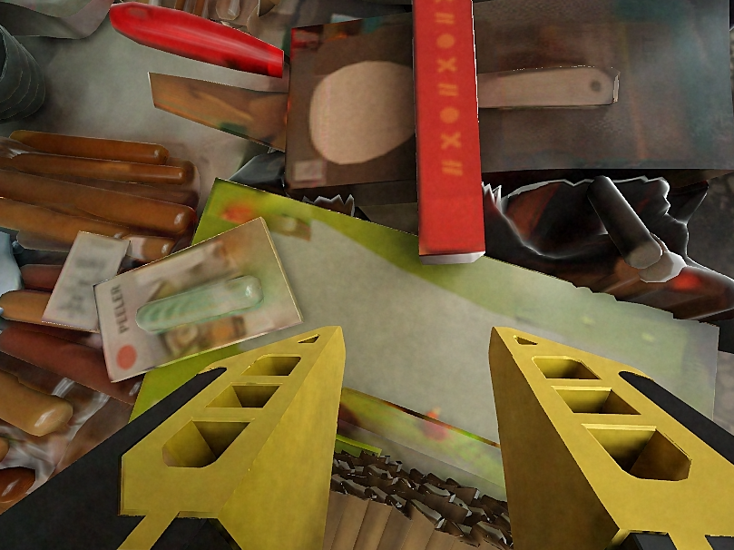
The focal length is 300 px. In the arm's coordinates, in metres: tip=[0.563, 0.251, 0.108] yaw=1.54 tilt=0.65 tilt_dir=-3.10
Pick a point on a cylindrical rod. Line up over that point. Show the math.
Cylindrical rod: pixel (622, 224)
Going straight down, the gripper lands at: (424, 315)
Gap right in the image ≈ 0.104 m
Gap up in the image ≈ 0.049 m
Image right, in the arm's axes = (cos(yaw), sin(yaw)) = (cos(1.54), sin(1.54)) = (0.031, 1.000)
Image up, in the arm's axes = (-sin(yaw), cos(yaw)) = (-1.000, 0.031)
Move = gap right × image right + gap up × image up = 0.104 × (0.031, 1.000) + 0.049 × (-1.000, 0.031) = (-0.046, 0.106) m
Target = tip + move = (0.563, 0.251) + (-0.046, 0.106) = (0.517, 0.357) m
Length of the move = √((-0.046)² + 0.106²) = 0.116 m
Lined up to begin with (within 0.02 m)? 0.116 ≥ 0.02, so no
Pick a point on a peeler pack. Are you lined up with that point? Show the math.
Peeler pack: pixel (228, 293)
Going straight down, the gripper lands at: (424, 315)
Gap right in the image ≈ -0.115 m
Gap up in the image ≈ 0.012 m
Image right, in the arm's axes = (cos(yaw), sin(yaw)) = (cos(1.54), sin(1.54)) = (0.031, 1.000)
Image up, in the arm's axes = (-sin(yaw), cos(yaw)) = (-1.000, 0.031)
Move = gap right × image right + gap up × image up = -0.115 × (0.031, 1.000) + 0.012 × (-1.000, 0.031) = (-0.016, -0.115) m
Target = tip + move = (0.563, 0.251) + (-0.016, -0.115) = (0.547, 0.136) m
Length of the move = √((-0.016)² + (-0.115)²) = 0.116 m
Lined up (within 0.02 m)? 0.116 ≥ 0.02, so no
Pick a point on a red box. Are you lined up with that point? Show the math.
Red box: pixel (433, 46)
Going straight down, the gripper lands at: (424, 315)
Gap right in the image ≈ 0.007 m
Gap up in the image ≈ 0.131 m
Image right, in the arm's axes = (cos(yaw), sin(yaw)) = (cos(1.54), sin(1.54)) = (0.031, 1.000)
Image up, in the arm's axes = (-sin(yaw), cos(yaw)) = (-1.000, 0.031)
Move = gap right × image right + gap up × image up = 0.007 × (0.031, 1.000) + 0.131 × (-1.000, 0.031) = (-0.131, 0.011) m
Target = tip + move = (0.563, 0.251) + (-0.131, 0.011) = (0.432, 0.262) m
Length of the move = √((-0.131)² + 0.011²) = 0.131 m
Lined up (within 0.02 m)? 0.131 ≥ 0.02, so no
